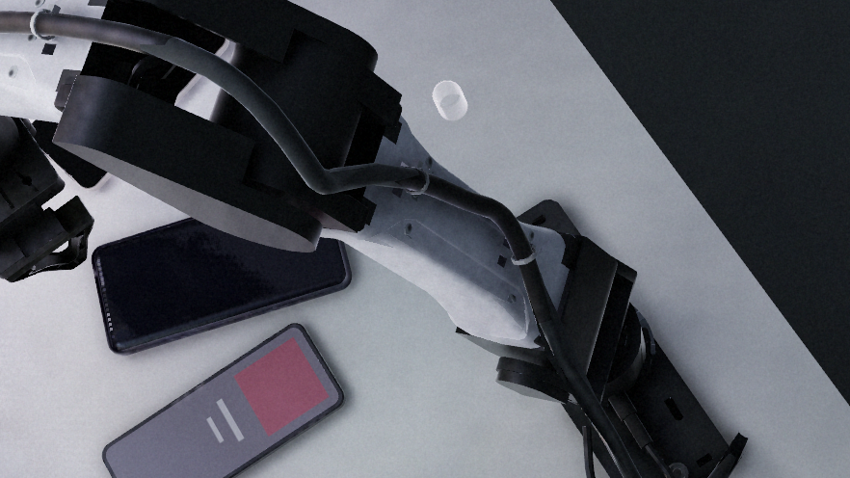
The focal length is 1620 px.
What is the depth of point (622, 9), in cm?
198.0
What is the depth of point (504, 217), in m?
0.788
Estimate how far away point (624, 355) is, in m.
0.939
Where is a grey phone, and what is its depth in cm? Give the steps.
Position in the image: (270, 374)
Endpoints: (194, 386), (248, 468)
Apparent span = sqrt((248 - 194)^2 + (468 - 386)^2) = 98 px
Actual span: about 6.5 cm
Distance from the camera = focal length * actual span / apparent span = 1620 * 6.5 / 98 = 107.4 cm
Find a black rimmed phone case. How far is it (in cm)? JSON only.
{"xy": [129, 352], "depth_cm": 106.4}
